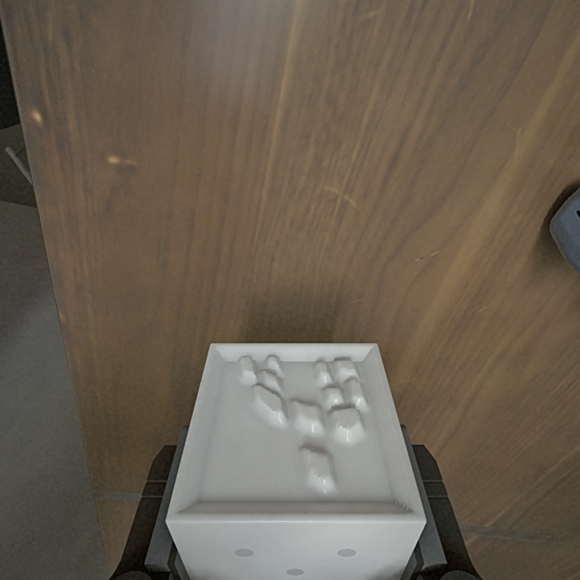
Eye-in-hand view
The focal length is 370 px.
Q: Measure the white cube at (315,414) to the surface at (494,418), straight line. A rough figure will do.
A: Approx. 24 cm.
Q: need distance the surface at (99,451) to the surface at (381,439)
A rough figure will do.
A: Approx. 30 cm.
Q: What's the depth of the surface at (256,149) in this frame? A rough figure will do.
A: Approx. 17 cm.
